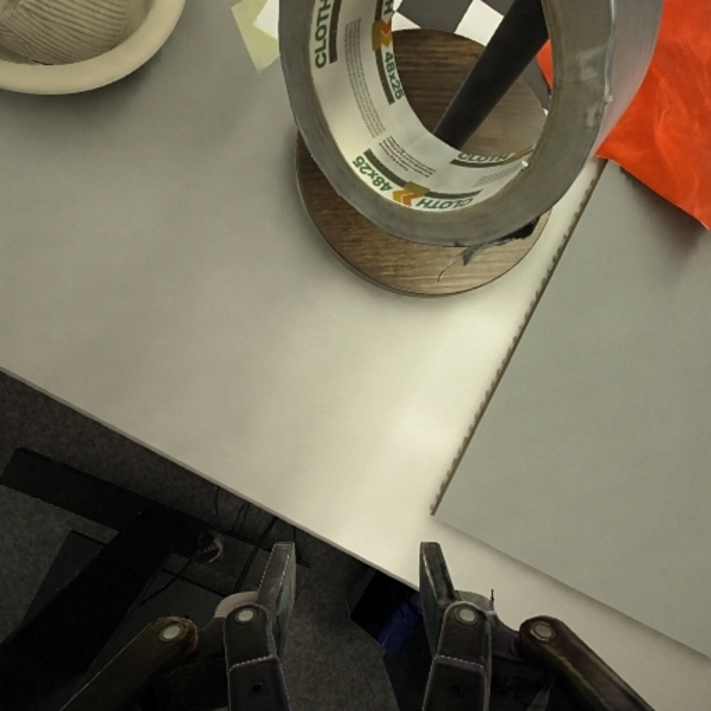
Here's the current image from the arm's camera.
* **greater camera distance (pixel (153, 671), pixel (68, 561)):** pixel (68, 561)
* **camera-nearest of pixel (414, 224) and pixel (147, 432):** pixel (414, 224)
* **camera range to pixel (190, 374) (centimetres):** 28.5
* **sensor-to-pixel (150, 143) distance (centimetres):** 28.7
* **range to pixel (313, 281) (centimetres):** 29.8
